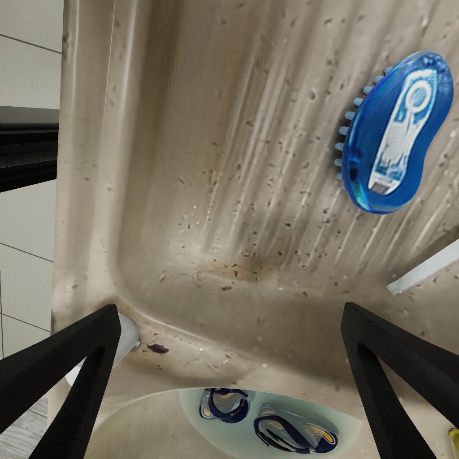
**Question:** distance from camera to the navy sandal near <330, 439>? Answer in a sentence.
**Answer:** From the viewpoint of this photo, the navy sandal near <330, 439> is 46.1 centimeters away.

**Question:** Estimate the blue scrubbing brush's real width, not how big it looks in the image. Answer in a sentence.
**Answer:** The estimated width of the blue scrubbing brush is 6.0 centimeters.

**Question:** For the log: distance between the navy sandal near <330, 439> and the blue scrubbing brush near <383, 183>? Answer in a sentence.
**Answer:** The segment joining the navy sandal near <330, 439> and the blue scrubbing brush near <383, 183> has a length of 45.2 centimeters.

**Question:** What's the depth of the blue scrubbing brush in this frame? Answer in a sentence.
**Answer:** The camera sees the blue scrubbing brush at a depth of 20.7 centimeters.

